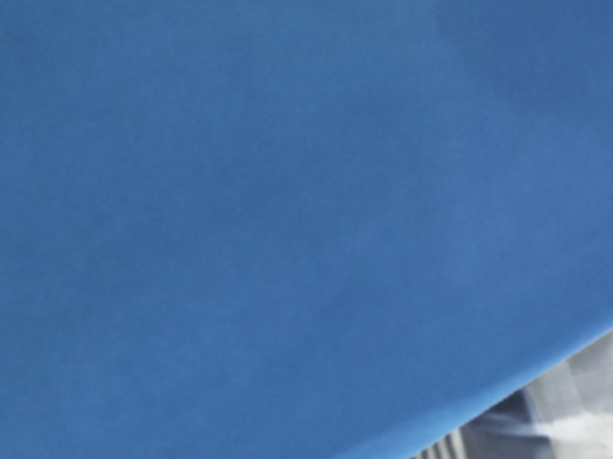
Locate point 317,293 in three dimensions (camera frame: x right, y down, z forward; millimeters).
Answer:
(3, 18, 326)

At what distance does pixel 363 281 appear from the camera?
33.2cm

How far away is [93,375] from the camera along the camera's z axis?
297 millimetres

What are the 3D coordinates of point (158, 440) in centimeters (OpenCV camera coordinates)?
(-4.1, 5.8, 30.9)

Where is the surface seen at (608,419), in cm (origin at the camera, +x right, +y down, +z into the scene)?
(18.1, 11.5, 70.1)

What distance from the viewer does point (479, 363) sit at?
1.174 ft

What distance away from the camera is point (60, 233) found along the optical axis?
0.287 m

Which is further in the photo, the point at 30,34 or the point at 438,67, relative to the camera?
the point at 438,67

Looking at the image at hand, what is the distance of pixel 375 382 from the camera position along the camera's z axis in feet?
1.117

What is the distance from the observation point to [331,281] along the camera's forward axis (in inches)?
12.88

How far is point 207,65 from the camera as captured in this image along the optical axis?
0.984ft

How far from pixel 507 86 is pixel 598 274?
7.2 centimetres

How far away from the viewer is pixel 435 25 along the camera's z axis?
0.330m

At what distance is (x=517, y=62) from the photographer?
0.345 meters

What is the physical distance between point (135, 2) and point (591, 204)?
0.161 meters

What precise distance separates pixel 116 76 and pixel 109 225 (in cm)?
3.8

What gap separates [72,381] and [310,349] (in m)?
0.071

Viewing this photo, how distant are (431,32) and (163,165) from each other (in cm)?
8.8
